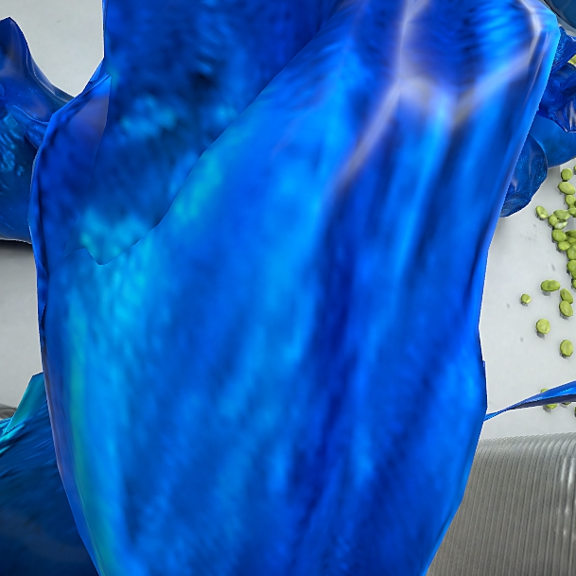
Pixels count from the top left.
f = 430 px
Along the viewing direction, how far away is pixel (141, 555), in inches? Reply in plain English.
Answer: The range from the camera to pixel (141, 555) is 1.8 in.
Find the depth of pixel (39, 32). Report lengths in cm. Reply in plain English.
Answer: From the viewpoint of this photo, pixel (39, 32) is 53.0 cm away.
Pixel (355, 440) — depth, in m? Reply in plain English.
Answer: Pixel (355, 440) has a depth from the camera of 0.052 m.
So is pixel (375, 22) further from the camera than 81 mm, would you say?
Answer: no
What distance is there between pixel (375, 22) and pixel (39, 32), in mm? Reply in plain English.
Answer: A straight line from pixel (375, 22) to pixel (39, 32) would be 644 mm long.
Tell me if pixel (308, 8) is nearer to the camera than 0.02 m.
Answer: no
